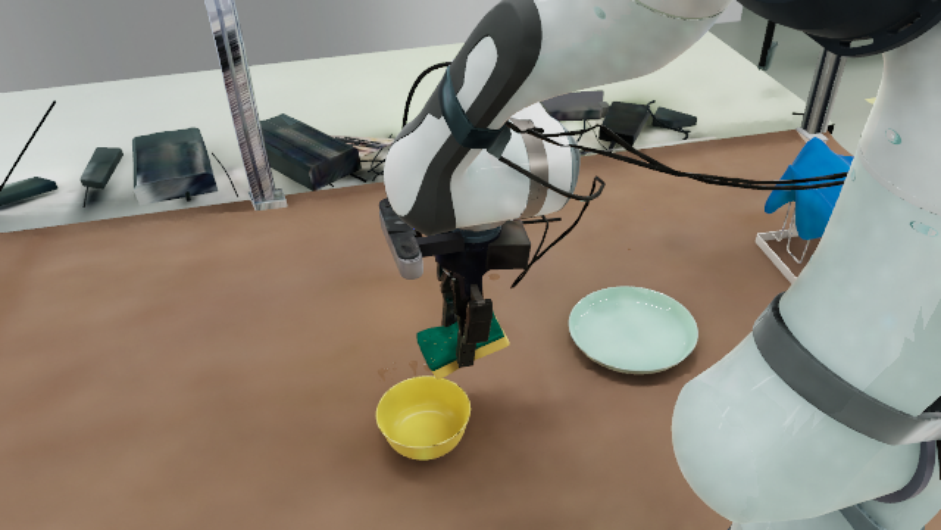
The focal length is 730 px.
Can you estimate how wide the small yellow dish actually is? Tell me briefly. About 0.4 feet, judging by the image.
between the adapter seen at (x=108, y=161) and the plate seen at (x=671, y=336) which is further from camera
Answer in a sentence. I think the adapter.
